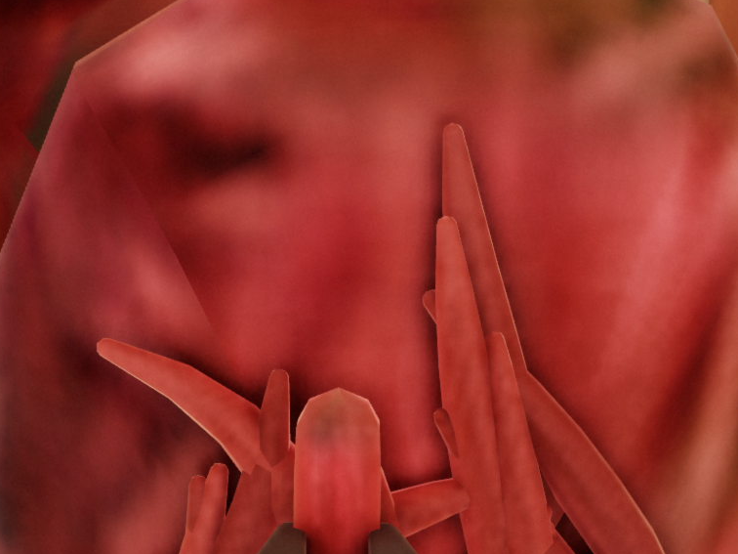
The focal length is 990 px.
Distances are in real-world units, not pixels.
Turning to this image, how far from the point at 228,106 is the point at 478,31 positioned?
0.04m

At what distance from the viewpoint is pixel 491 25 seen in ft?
0.44

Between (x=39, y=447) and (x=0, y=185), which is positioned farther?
(x=0, y=185)

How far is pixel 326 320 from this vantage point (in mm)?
137

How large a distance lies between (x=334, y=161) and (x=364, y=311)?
0.068 ft

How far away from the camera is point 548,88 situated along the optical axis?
136 millimetres

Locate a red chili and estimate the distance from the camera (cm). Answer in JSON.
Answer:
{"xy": [339, 535], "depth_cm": 10.6}

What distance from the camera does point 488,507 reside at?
0.443ft

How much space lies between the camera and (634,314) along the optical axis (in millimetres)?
139

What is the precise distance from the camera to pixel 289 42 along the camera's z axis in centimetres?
13.4

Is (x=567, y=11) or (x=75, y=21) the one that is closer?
(x=567, y=11)

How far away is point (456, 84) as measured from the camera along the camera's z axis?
0.14 m

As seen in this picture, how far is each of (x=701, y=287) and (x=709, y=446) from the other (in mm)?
24

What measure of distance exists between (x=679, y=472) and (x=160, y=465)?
0.07 metres

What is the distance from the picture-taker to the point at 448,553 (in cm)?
14.1

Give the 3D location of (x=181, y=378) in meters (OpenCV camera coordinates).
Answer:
(-0.025, 0.014, 0.132)

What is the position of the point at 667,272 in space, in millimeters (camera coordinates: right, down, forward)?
(41, -1, 140)
